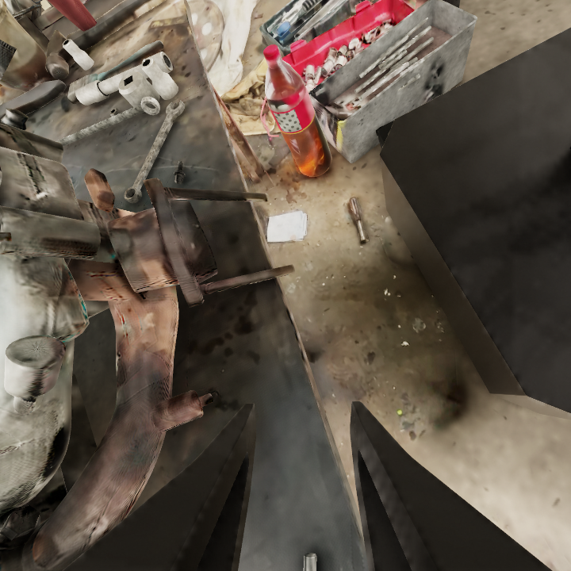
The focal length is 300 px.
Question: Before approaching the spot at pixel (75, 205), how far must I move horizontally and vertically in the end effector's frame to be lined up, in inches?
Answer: 5.2 inches to the left, then 2.3 inches up

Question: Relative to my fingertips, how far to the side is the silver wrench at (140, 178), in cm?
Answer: 18.9 centimetres to the left

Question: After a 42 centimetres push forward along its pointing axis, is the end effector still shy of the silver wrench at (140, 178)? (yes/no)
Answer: no

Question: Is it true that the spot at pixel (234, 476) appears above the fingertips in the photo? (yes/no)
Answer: no

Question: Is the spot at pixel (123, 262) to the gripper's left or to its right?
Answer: left

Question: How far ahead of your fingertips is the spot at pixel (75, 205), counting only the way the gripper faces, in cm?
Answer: 10.6 centimetres

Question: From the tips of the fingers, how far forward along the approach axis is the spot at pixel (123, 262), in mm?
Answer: 110 millimetres

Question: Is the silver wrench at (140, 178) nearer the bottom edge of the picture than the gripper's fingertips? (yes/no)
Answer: no

